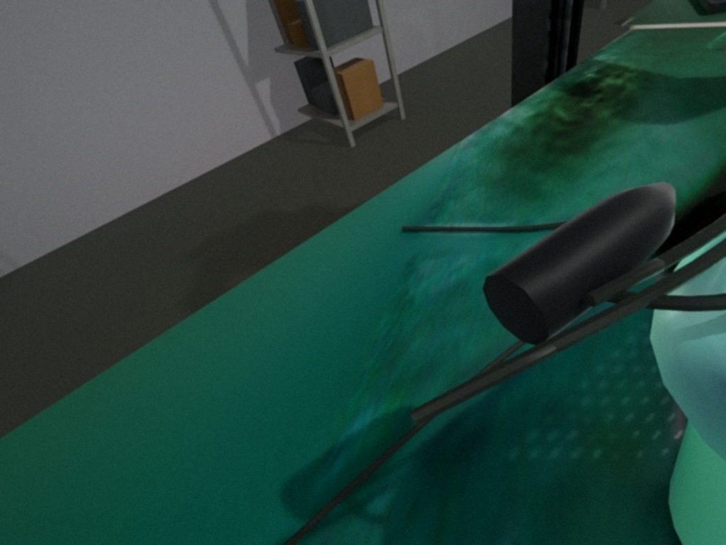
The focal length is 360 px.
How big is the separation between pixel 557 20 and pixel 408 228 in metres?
0.776

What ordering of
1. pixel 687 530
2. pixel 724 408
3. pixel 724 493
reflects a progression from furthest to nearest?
pixel 687 530 → pixel 724 493 → pixel 724 408

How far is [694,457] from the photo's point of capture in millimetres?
107

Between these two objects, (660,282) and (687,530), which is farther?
(687,530)

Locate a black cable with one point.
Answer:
(440,228)

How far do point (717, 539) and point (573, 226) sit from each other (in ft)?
0.340

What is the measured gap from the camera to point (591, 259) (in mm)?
86

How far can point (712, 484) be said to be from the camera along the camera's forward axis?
0.099m

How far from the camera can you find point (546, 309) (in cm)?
8.2

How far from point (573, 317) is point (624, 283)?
1.4cm

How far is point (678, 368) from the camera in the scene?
0.078 m

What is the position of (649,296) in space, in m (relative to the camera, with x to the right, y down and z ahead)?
(0.064, 0.005, 0.079)

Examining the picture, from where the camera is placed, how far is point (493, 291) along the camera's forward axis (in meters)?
0.096

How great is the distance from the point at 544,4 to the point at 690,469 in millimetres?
937

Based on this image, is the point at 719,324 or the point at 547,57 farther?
the point at 547,57

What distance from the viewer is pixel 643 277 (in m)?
0.084

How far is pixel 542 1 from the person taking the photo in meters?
0.750

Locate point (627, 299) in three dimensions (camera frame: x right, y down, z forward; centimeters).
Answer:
(5.9, 0.6, 8.0)
